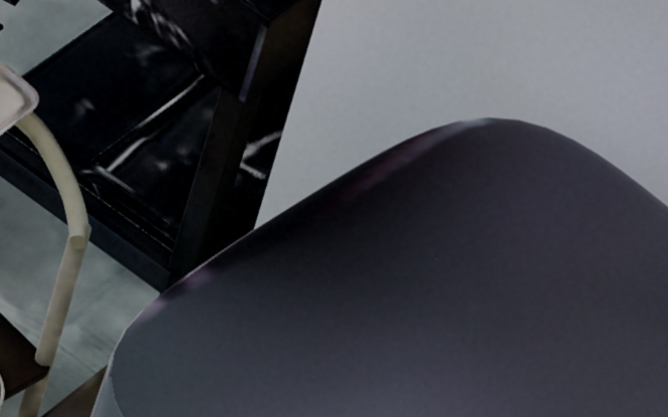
Tell me how far into the scene the soap dish at (x=3, y=100) sits, measured from the camera. -> 4.34 m
How far from the camera would you say the surface at (x=213, y=3) is? -> 4.45 m
Compute the depth of the surface at (x=57, y=325) in camera coordinates. -> 4.43 m
